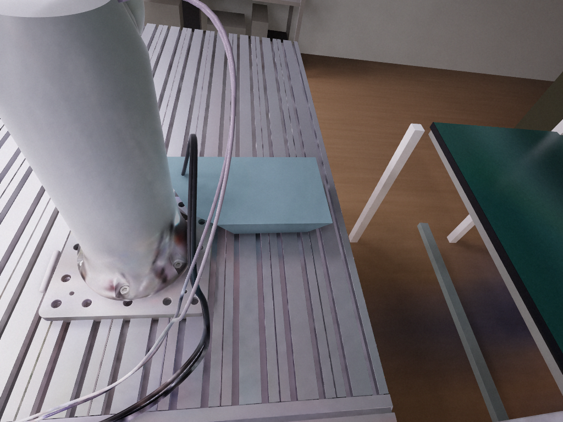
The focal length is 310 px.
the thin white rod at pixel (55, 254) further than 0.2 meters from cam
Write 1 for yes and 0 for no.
1
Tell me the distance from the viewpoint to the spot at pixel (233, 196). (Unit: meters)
Maybe 0.574 meters.
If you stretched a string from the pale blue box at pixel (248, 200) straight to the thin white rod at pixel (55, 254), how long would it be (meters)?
Best guess: 0.321 meters.
